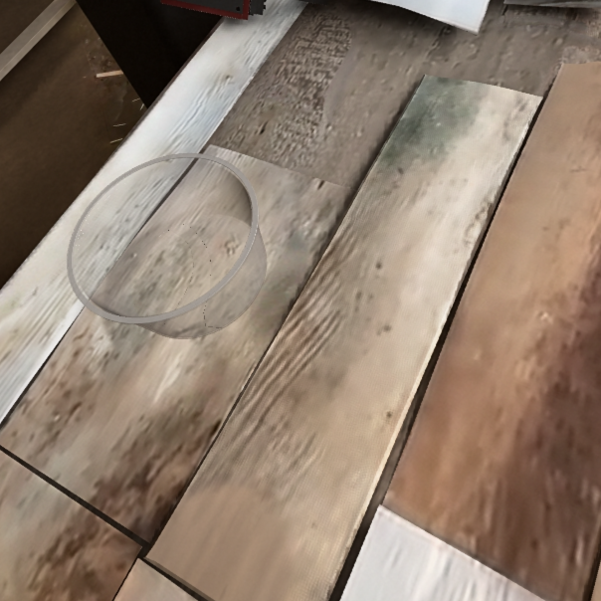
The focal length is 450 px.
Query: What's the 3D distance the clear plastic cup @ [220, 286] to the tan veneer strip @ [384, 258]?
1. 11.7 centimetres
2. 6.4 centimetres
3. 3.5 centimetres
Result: 1
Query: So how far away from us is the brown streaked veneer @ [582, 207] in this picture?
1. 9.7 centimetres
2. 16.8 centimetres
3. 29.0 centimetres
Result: 3
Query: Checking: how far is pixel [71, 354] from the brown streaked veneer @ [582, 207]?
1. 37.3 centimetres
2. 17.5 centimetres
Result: 1
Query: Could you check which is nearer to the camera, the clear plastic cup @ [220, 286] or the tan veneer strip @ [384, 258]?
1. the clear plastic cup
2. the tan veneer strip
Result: 1
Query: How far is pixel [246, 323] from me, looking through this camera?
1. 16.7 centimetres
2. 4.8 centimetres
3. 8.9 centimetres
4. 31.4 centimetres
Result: 4
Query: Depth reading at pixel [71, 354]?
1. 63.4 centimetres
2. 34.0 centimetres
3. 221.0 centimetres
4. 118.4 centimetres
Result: 2
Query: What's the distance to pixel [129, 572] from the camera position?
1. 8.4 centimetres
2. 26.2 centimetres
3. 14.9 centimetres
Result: 2
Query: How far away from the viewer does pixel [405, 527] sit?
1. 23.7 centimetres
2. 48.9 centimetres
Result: 1
